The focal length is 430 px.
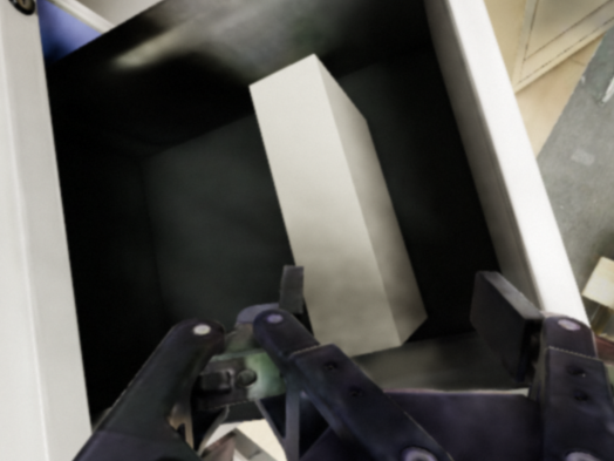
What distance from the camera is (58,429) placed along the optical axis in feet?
0.749

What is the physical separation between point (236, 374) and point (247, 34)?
36.0 cm

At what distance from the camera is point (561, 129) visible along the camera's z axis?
1.533 metres

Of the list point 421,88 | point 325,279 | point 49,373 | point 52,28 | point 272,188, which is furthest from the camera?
point 272,188

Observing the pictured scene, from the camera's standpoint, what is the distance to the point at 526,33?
0.577 meters

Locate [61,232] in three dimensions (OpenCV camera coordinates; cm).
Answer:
(-15.3, 0.1, 26.2)

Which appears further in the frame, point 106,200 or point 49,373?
point 106,200

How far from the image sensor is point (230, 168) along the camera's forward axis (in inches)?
22.07

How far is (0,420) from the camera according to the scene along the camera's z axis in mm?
234

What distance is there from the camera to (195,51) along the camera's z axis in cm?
40.0

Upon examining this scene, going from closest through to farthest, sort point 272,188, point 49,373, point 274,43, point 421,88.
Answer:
point 49,373 → point 274,43 → point 421,88 → point 272,188

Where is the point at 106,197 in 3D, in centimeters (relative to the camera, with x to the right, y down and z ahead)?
(-25.6, -4.2, 53.9)

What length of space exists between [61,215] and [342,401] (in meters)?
0.250

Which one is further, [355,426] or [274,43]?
[274,43]

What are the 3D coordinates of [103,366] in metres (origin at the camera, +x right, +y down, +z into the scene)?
(-0.226, 0.151, 0.470)

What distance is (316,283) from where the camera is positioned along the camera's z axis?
1.064 feet

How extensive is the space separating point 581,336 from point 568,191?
1.643 meters

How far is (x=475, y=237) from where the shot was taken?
44.5 cm

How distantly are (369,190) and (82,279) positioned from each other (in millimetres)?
335

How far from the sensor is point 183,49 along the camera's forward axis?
0.394 metres

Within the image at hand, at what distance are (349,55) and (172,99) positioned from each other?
0.662 ft

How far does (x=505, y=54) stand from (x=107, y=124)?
585mm
